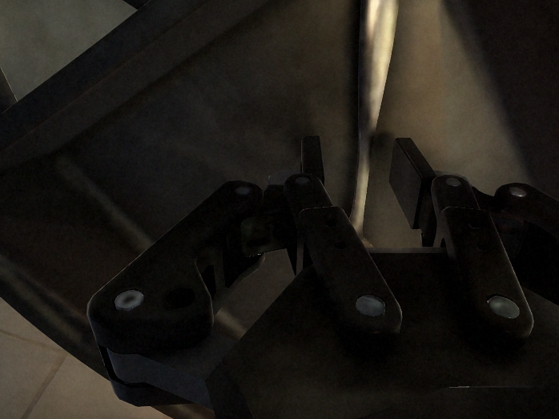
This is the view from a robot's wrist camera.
fingertip move to the spot at pixel (350, 21)	left by 3 millimeters, up by 52 millimeters and forward by 14 millimeters
shift to point the fingers at the spot at pixel (168, 127)	left by 80 millimeters and up by 10 millimeters
the spot at pixel (5, 320) left/right from fingers	left by 214 millimeters
TCP to the spot at pixel (168, 127) along tool axis	11 millimeters
Wrist image vertical direction from the gripper's centerline for the spot at pixel (5, 320)	down
